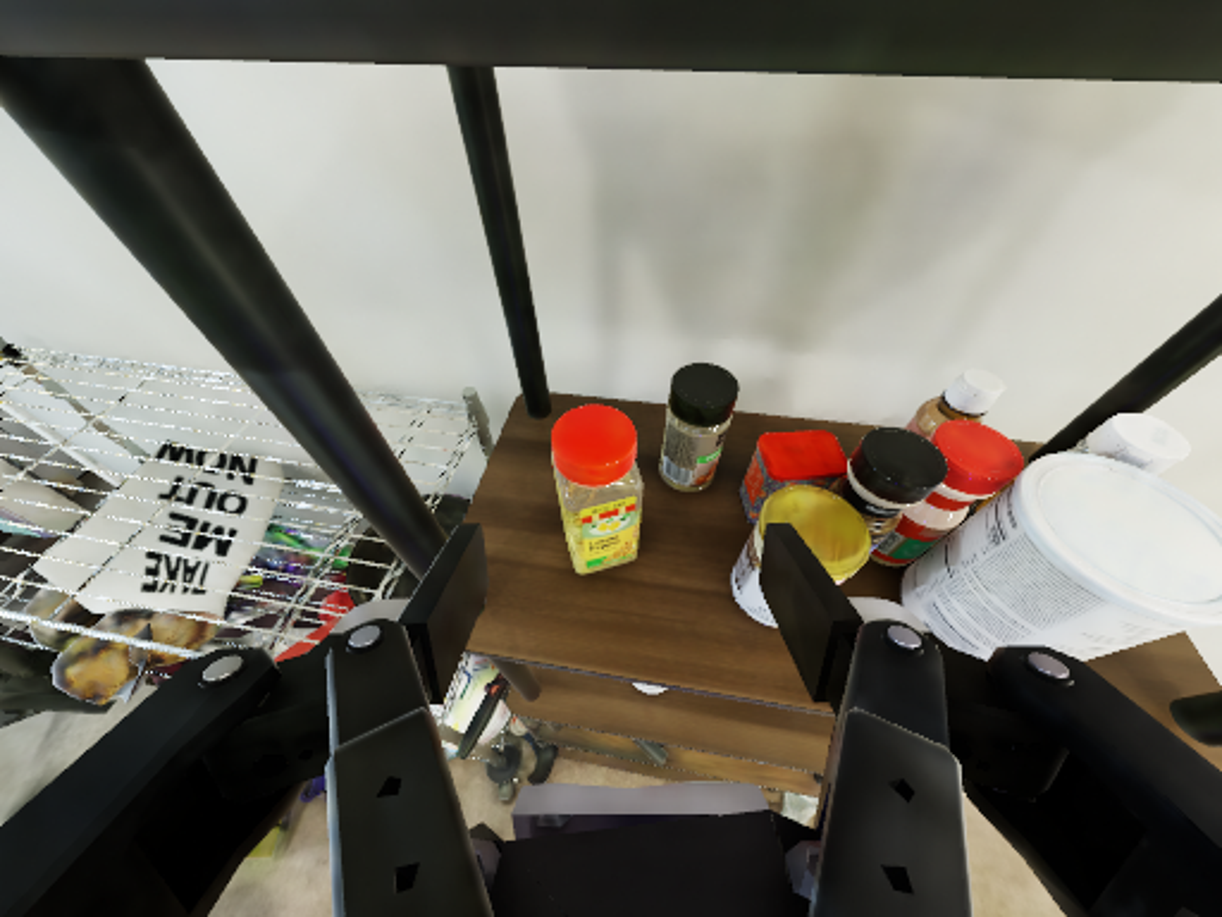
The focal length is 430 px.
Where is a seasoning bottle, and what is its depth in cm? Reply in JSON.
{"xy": [600, 528], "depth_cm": 31.2}
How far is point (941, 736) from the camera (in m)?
0.056
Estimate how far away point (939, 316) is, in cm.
47.5
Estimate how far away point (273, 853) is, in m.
1.035
